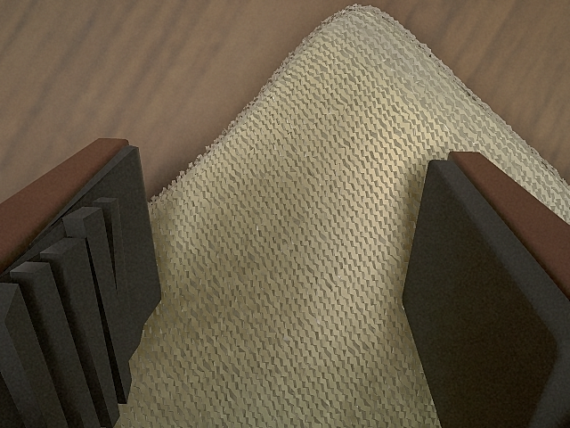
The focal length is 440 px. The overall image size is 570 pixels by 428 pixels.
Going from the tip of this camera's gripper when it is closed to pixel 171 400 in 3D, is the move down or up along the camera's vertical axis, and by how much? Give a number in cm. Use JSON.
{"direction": "down", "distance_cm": 2.8}

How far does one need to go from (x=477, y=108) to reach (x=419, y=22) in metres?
0.03

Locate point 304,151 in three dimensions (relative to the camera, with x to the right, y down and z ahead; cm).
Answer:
(0.3, -1.1, 7.8)

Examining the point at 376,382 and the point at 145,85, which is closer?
the point at 376,382

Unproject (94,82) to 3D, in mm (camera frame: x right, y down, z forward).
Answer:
(-44, -30, 101)

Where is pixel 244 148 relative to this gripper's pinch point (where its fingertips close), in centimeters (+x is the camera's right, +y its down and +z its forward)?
(-0.7, -1.4, 1.3)

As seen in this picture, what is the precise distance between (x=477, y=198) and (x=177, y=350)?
0.05 m

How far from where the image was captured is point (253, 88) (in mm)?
100

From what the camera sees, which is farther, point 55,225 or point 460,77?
point 460,77

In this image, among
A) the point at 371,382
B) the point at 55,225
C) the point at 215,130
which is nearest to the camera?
the point at 55,225

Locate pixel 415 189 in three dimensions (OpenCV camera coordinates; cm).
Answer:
(2.2, -0.4, 7.3)

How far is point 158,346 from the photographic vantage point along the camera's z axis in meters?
0.07

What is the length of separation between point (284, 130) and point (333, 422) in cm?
5.0

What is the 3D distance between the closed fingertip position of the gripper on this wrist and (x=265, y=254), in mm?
11

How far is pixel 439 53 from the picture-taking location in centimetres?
10.0

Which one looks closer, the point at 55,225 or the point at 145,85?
the point at 55,225

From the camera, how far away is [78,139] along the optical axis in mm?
99

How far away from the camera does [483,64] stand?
0.10 m

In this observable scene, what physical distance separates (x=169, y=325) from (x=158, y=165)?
0.04 m

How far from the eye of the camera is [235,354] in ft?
0.24

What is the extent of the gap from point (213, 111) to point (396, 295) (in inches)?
2.26

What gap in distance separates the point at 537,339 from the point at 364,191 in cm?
4.5

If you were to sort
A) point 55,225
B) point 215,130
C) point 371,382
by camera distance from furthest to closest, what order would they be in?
point 215,130
point 371,382
point 55,225

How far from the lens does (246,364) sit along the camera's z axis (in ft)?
0.24

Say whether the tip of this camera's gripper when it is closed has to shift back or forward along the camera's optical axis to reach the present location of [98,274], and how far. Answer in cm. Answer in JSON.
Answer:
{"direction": "back", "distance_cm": 2.2}

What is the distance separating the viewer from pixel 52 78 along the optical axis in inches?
3.98

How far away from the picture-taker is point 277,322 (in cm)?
7.4
